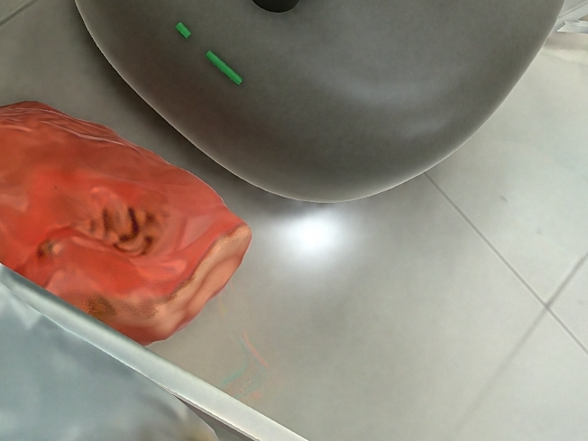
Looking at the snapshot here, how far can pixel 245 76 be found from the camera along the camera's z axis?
0.588 meters

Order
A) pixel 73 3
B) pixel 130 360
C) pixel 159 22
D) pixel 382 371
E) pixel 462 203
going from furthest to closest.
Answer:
pixel 462 203
pixel 382 371
pixel 73 3
pixel 159 22
pixel 130 360

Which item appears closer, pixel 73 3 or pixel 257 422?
pixel 257 422

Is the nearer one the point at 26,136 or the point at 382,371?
the point at 26,136

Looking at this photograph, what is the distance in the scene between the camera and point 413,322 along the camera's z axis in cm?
88.5

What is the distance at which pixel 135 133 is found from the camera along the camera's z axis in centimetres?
79.0

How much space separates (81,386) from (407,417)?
1.992 feet

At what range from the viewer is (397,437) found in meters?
0.850

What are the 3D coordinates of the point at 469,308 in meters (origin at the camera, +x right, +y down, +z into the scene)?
(0.251, 0.126, 0.918)

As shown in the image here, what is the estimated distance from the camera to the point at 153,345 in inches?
29.89

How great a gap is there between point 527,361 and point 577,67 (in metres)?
0.493

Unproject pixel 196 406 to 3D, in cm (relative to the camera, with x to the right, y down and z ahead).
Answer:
(-6.0, 11.4, 38.3)

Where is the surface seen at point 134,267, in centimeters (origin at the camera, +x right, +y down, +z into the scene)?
(-15.6, 4.6, 60.5)

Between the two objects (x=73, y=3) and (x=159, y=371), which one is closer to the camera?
(x=159, y=371)

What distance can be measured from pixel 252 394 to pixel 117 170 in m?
0.332

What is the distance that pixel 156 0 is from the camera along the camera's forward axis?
0.573 metres

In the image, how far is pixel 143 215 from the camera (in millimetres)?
633

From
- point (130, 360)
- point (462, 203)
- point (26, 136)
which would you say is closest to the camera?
point (130, 360)

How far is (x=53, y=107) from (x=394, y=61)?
1.389ft

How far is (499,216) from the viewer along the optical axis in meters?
0.961

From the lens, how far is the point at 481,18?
0.669 metres

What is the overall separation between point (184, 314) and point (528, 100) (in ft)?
2.227

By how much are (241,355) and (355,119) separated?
351mm
